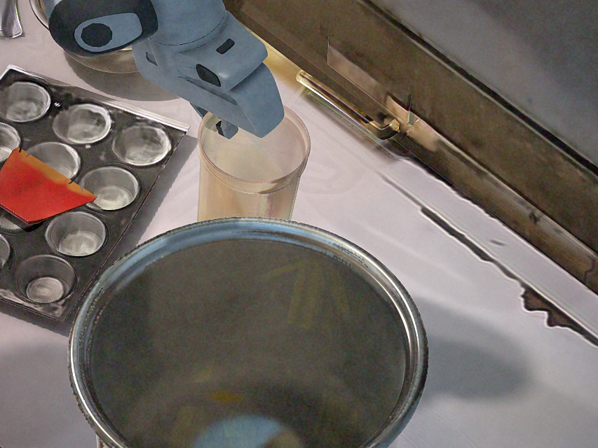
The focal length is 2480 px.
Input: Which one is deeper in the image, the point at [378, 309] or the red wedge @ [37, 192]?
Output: The red wedge @ [37, 192]
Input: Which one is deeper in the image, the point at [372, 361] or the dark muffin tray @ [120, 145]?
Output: The dark muffin tray @ [120, 145]
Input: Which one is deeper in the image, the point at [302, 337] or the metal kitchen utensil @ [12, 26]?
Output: The metal kitchen utensil @ [12, 26]
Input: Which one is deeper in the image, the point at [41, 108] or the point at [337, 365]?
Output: The point at [41, 108]
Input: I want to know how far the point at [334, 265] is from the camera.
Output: Approximately 2.53 m
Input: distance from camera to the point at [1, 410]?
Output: Approximately 2.74 m
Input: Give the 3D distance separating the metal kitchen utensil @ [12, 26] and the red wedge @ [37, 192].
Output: Approximately 0.30 m
